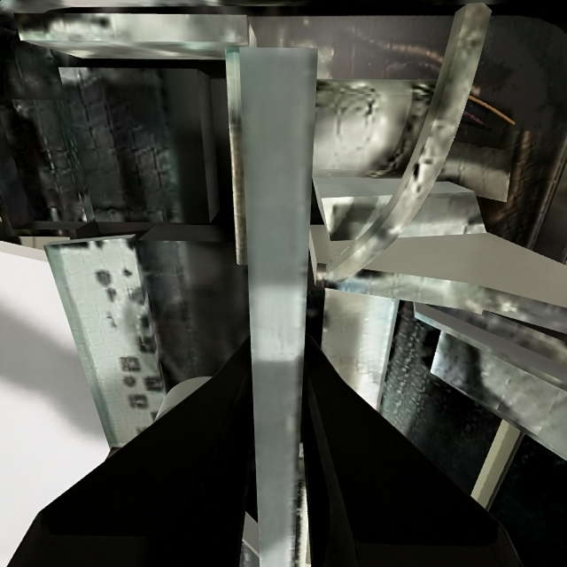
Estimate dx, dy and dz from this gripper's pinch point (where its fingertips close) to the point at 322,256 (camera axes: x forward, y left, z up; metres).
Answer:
(0.015, -0.016, 0.033)

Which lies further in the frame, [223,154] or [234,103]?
[223,154]

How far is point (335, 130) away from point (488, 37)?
104mm

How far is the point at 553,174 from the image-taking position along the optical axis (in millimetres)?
158

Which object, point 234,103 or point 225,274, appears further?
point 225,274

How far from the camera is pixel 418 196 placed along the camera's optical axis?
7.7 centimetres

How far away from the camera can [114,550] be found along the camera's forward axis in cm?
3.7

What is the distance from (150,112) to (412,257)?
11.5 centimetres

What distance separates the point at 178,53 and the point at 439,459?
0.665 feet

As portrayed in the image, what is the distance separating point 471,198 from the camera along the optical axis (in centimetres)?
11.0

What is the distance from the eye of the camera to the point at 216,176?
6.22 inches

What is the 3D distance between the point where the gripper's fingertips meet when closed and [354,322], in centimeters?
5.2

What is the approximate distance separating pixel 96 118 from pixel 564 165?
0.672 feet

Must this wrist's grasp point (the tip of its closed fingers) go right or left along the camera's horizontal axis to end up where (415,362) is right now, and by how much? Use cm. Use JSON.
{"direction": "right", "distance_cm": 6.0}

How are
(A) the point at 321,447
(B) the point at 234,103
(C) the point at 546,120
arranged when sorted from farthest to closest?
(C) the point at 546,120 → (B) the point at 234,103 → (A) the point at 321,447

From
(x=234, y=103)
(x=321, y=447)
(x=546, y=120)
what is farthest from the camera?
(x=546, y=120)

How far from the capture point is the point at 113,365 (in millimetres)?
174

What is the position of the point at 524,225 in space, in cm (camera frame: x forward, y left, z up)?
(16.9, -12.2, 2.9)

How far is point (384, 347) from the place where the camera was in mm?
162

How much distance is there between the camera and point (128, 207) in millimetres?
143

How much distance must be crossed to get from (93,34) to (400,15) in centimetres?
11.3

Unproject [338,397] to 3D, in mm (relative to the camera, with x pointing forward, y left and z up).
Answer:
(70, -12, -24)

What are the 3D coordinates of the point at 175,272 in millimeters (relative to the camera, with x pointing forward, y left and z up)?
(155, 50, 5)

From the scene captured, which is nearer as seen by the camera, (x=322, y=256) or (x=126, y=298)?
(x=322, y=256)

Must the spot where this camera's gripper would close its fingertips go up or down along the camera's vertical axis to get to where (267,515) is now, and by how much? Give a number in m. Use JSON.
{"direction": "down", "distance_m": 0.059}

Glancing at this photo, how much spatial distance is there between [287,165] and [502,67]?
135mm

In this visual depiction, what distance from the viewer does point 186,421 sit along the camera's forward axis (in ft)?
0.200
